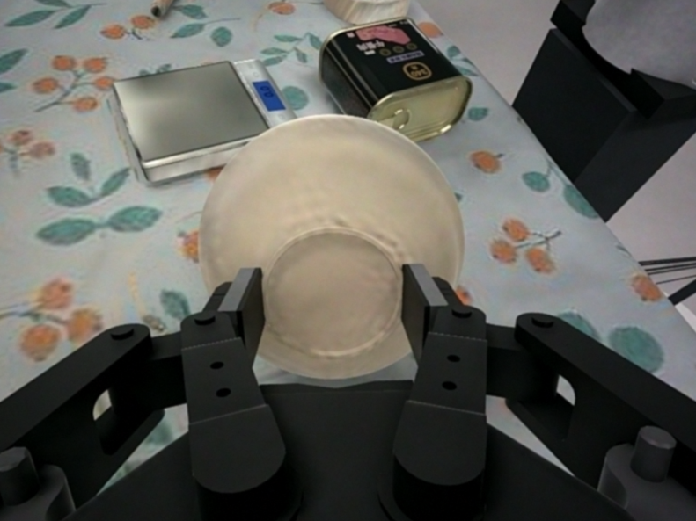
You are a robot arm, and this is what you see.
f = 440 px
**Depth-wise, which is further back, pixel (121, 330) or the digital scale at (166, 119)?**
digital scale at (166, 119)

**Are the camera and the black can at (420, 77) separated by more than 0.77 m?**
no

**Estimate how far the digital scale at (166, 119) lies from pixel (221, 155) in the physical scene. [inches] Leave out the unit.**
2

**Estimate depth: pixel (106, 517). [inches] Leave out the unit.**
2

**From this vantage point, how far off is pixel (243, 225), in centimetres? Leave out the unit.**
16

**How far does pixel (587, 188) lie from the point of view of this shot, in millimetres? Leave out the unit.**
535

